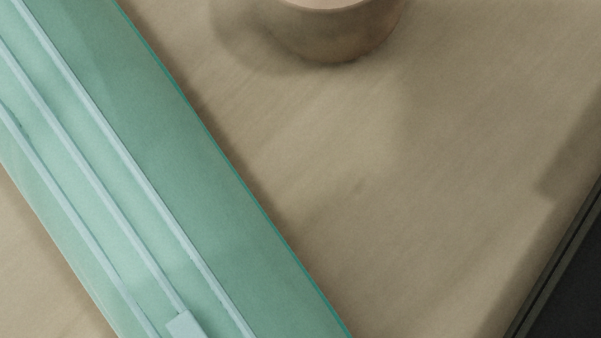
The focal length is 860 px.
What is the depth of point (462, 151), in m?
0.328
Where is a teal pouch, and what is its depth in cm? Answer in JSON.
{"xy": [14, 61], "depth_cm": 24.5}
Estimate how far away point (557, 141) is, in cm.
32.8
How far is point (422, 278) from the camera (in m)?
0.321
